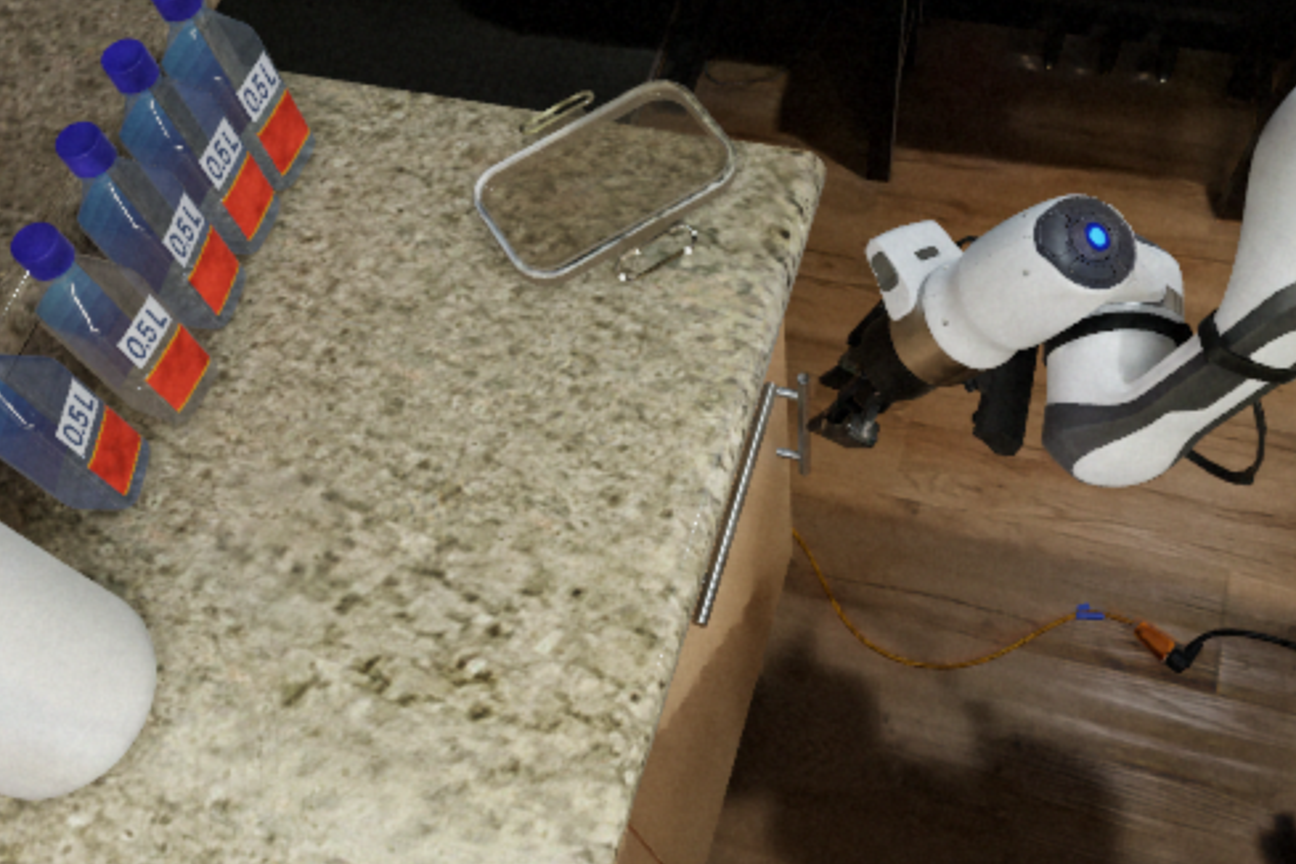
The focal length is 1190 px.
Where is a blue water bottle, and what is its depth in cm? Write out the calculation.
Position in the image: (6, 420)
Opposite edges: (21, 472), (84, 384)
Span in the image = sqrt((84 - 21)^2 + (472 - 384)^2) = 108 px
Physical span: about 7.2 cm
Depth = focal length * physical span / span in the image = 1190 * 7.2 / 108 = 79.3 cm
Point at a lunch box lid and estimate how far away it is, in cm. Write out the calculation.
Position in the image: (671, 136)
Opposite edges: (499, 246), (718, 127)
Span in the image = sqrt((718 - 499)^2 + (246 - 127)^2) = 249 px
Physical span: about 18.8 cm
Depth = focal length * physical span / span in the image = 1190 * 18.8 / 249 = 89.8 cm
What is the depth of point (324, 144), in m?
0.955
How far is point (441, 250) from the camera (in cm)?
89.8
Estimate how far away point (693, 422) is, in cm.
81.2
